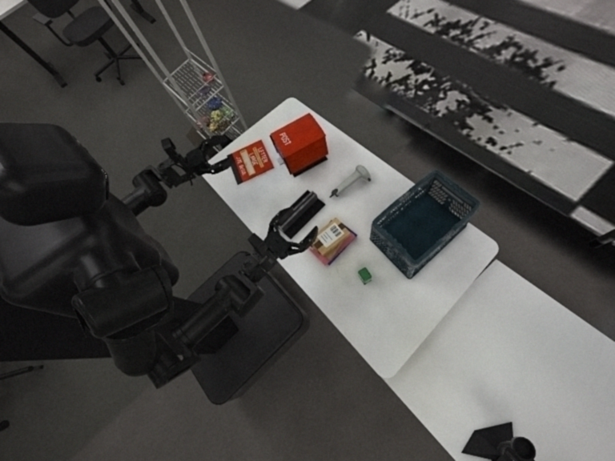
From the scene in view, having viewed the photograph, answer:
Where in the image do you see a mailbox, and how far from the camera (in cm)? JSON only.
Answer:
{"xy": [294, 152], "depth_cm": 112.2}

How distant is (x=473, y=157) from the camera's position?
6.551ft

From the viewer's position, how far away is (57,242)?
0.502 meters

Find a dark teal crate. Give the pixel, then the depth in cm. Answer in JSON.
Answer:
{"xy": [423, 221], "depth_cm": 108.6}

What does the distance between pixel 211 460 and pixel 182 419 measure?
0.288m

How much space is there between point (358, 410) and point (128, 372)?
4.340 ft

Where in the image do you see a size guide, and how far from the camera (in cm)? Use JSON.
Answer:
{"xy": [240, 167], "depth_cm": 134.9}

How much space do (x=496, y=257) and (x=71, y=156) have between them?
200.4 centimetres

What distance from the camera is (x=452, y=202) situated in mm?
1011

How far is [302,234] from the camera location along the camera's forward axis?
3.813 ft

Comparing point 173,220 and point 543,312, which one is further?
point 173,220

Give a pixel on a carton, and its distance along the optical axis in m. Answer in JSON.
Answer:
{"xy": [331, 232], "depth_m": 1.073}

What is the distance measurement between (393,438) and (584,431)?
2.983 ft

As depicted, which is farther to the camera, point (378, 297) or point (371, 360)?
point (378, 297)

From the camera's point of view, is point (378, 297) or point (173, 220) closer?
point (378, 297)

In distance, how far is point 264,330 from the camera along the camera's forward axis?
4.778 feet

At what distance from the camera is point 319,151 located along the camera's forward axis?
119.6 centimetres

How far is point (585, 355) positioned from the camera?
86.8cm

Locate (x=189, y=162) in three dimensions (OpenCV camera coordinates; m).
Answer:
(-0.420, -0.244, 1.003)

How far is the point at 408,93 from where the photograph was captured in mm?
2322

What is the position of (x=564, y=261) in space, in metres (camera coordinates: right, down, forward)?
(1.497, 0.179, 1.640)
